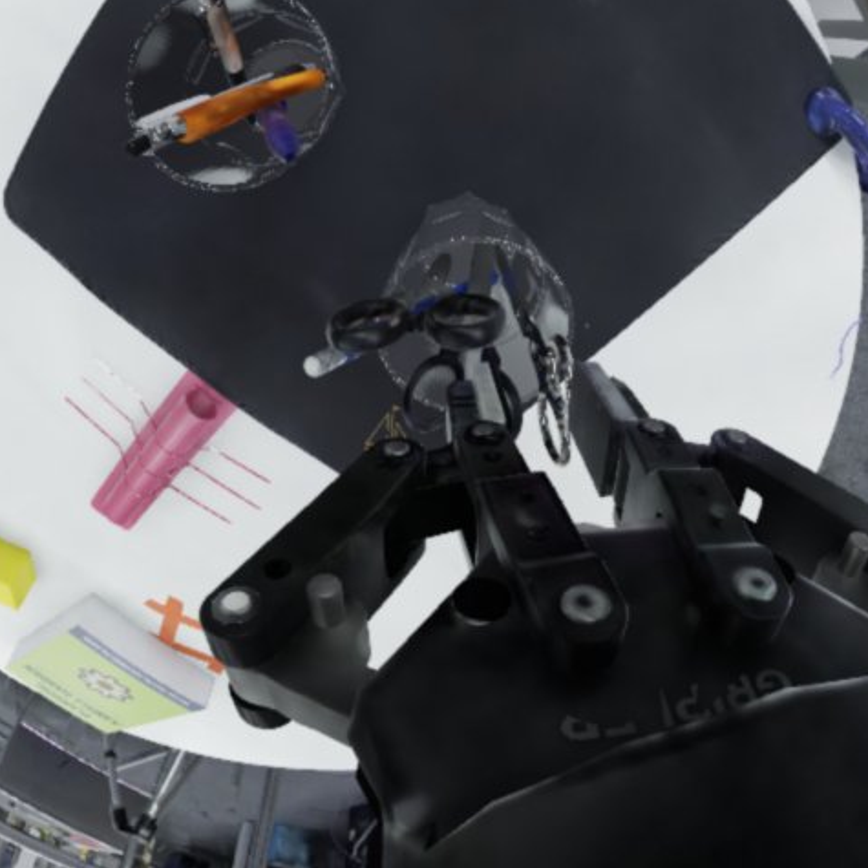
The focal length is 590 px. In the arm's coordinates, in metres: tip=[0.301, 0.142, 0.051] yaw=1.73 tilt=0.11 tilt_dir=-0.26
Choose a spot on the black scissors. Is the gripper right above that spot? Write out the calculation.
Black scissors: at (483, 304)
Where the gripper would land: (493, 241)
Error right in the image ≈ -0.011 m
Error up in the image ≈ 0.006 m (measured in the arm's xy plane; from this camera angle, the point appears below the landing spot)
Image right, in the arm's axes = (cos(yaw), sin(yaw)) = (cos(1.73), sin(1.73)) = (-0.159, 0.987)
Image up, in the arm's axes = (-sin(yaw), cos(yaw)) = (-0.987, -0.159)
Move = error right × image right + error up × image up = -0.011 × (-0.159, 0.987) + 0.006 × (-0.987, -0.159) = (-0.004, -0.012) m
Target = tip + move = (0.301, 0.142) + (-0.004, -0.012) = (0.297, 0.130) m
Length of the move = √((-0.004)² + (-0.012)²) = 0.013 m
Lined up (within 0.02 m)? 0.013 < 0.02, so yes
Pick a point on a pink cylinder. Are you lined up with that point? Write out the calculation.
Pink cylinder: at (159, 437)
Where the gripper would land: (493, 241)
Error right in the image ≈ -0.223 m
Error up in the image ≈ -0.133 m
Image right, in the arm's axes = (cos(yaw), sin(yaw)) = (cos(1.73), sin(1.73)) = (-0.159, 0.987)
Image up, in the arm's axes = (-sin(yaw), cos(yaw)) = (-0.987, -0.159)
Move = error right × image right + error up × image up = -0.223 × (-0.159, 0.987) + (-0.133) × (-0.987, -0.159) = (0.167, -0.199) m
Target = tip + move = (0.301, 0.142) + (0.167, -0.199) = (0.468, -0.057) m
Length of the move = √(0.167² + (-0.199)²) = 0.260 m
Lined up (within 0.02 m)? 0.260 ≥ 0.02, so no
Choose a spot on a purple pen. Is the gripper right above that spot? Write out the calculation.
Purple pen: at (285, 137)
Where the gripper would land: (493, 241)
Error right in the image ≈ -0.077 m
Error up in the image ≈ 0.067 m
Image right, in the arm's axes = (cos(yaw), sin(yaw)) = (cos(1.73), sin(1.73)) = (-0.159, 0.987)
Image up, in the arm's axes = (-sin(yaw), cos(yaw)) = (-0.987, -0.159)
Move = error right × image right + error up × image up = -0.077 × (-0.159, 0.987) + 0.067 × (-0.987, -0.159) = (-0.054, -0.087) m
Target = tip + move = (0.301, 0.142) + (-0.054, -0.087) = (0.247, 0.055) m
Length of the move = √((-0.054)² + (-0.087)²) = 0.102 m
Lined up (within 0.02 m)? 0.102 ≥ 0.02, so no
